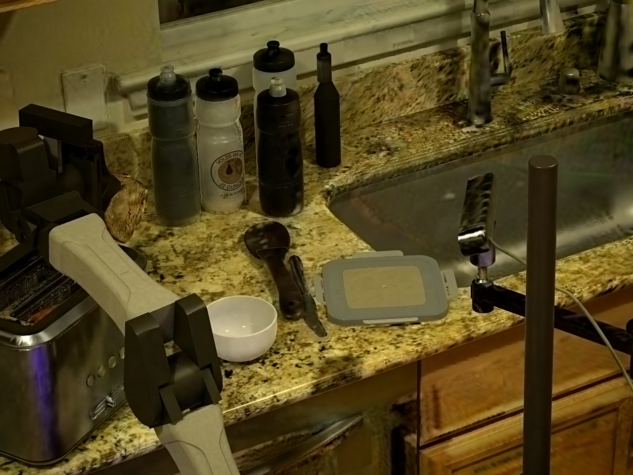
the slim black bottle at 331,145 how wide
Measure in metres.
Answer:
0.04 m
Do you know how wide the black bottle at 288,202 is? Measure in metres.
Answer:
0.07 m
How long do you think the slim black bottle at 331,145 is? Measure in metres.
Answer:
0.22 m
Grasp planning: width of the grey water bottle at 180,149? Measure in metres.
Answer:
0.07 m
Determine the distance from the black bottle at 288,202 to the faucet at 481,85. Measure in metres.
Answer:
0.47 m
